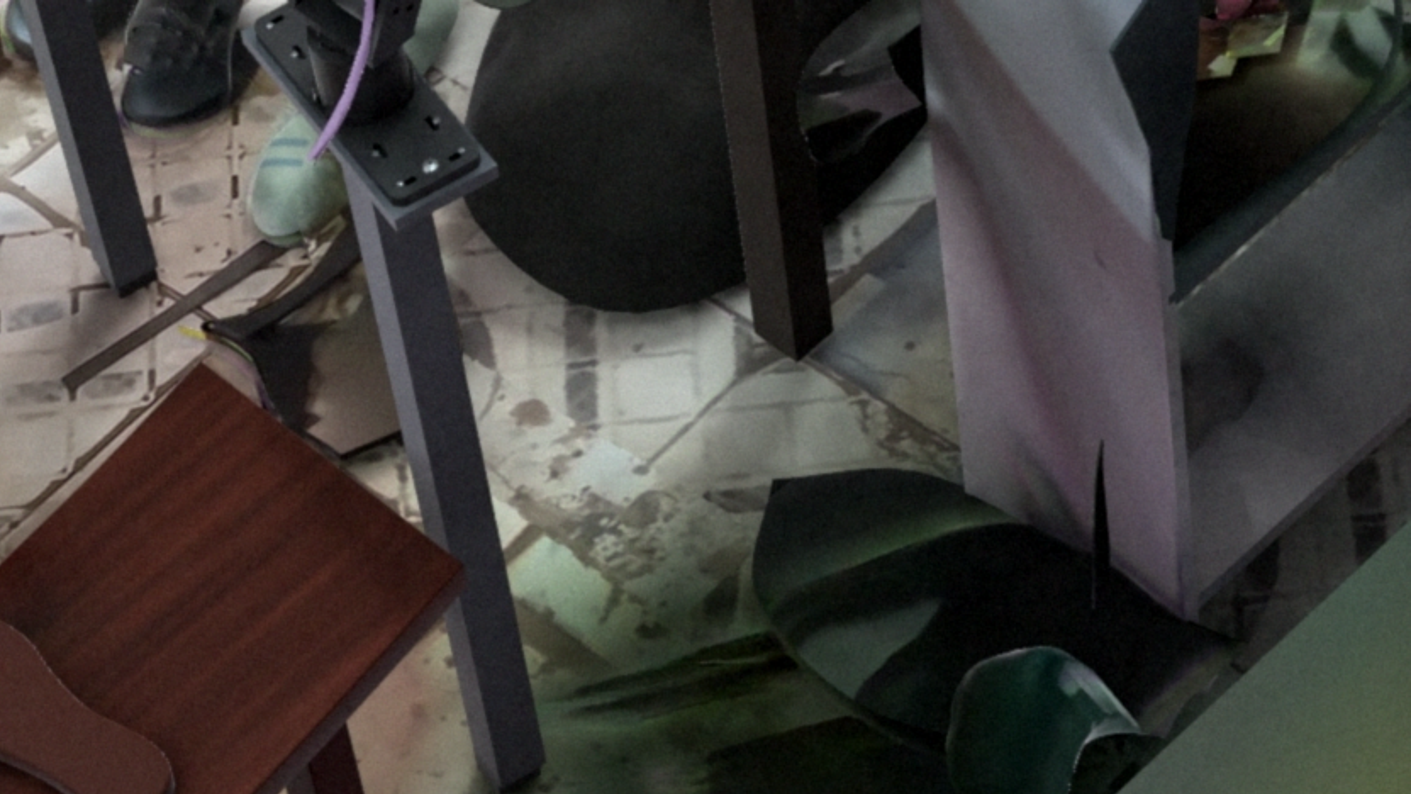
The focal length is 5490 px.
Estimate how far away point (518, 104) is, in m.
4.631
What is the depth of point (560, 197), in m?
4.591
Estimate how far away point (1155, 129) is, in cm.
378.3
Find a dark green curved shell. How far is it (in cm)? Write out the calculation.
Location: (996, 723)
Opposite edges: (961, 683), (1073, 768)
Size in pixels = √((1073 - 961)² + (768 - 683)²) = 141 px
Real size ≈ 11.1 cm
Depth = focal length · real size / size in pixels = 5490 · 11.1 / 141 = 432.2 cm
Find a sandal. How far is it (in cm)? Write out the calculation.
Location: (178, 48)
Opposite edges: (124, 63), (230, 71)
Size in pixels = √((230 - 124)² + (71 - 63)²) = 106 px
Real size ≈ 9.7 cm
Depth = focal length · real size / size in pixels = 5490 · 9.7 / 106 = 502.4 cm
